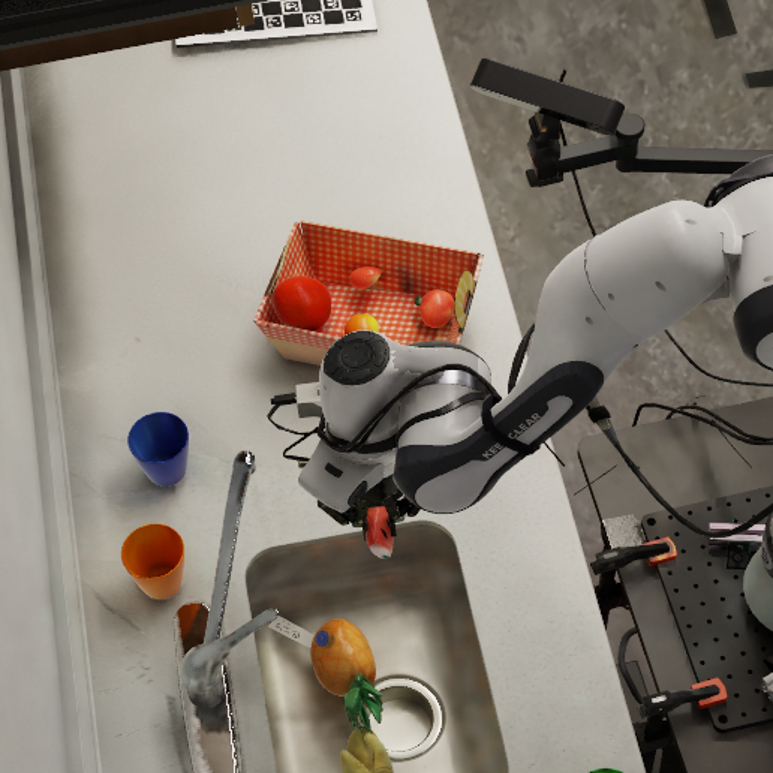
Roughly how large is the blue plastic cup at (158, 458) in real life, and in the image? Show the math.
Actual size: about 9.4 cm
Opposite edges: (158, 412), (158, 484)
Apparent size = 484 - 412 = 72 px
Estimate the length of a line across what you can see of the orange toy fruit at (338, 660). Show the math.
Actual size: about 8.0 cm
Opposite edges: (317, 678), (365, 638)
Apparent size = sqrt((365 - 317)^2 + (678 - 638)^2) = 62 px
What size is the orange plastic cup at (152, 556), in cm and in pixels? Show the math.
Actual size: about 9.1 cm
Opposite edges: (152, 524), (152, 597)
Apparent size = 597 - 524 = 73 px
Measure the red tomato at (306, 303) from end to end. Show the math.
Actual size: about 7.5 cm
Opposite edges: (273, 303), (330, 303)
Apparent size = 330 - 273 = 57 px
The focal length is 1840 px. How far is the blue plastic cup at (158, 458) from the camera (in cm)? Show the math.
Depth = focal length * actual size / apparent size = 1840 * 9.4 / 72 = 240.2 cm
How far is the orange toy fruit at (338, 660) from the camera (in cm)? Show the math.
Depth = focal length * actual size / apparent size = 1840 * 8.0 / 62 = 237.4 cm
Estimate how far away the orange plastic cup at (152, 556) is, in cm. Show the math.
Depth = focal length * actual size / apparent size = 1840 * 9.1 / 73 = 229.4 cm
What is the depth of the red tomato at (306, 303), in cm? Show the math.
Depth = focal length * actual size / apparent size = 1840 * 7.5 / 57 = 242.1 cm
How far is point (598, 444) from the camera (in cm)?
242.8
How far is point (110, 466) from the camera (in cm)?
241.6
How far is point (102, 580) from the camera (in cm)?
232.4
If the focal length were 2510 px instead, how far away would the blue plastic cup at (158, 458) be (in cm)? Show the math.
Depth = focal length * actual size / apparent size = 2510 * 9.4 / 72 = 327.7 cm
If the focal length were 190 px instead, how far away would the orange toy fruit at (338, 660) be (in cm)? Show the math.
Depth = focal length * actual size / apparent size = 190 * 8.0 / 62 = 24.5 cm
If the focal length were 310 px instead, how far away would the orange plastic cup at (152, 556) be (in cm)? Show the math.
Depth = focal length * actual size / apparent size = 310 * 9.1 / 73 = 38.6 cm
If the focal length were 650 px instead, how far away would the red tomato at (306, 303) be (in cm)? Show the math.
Depth = focal length * actual size / apparent size = 650 * 7.5 / 57 = 85.5 cm
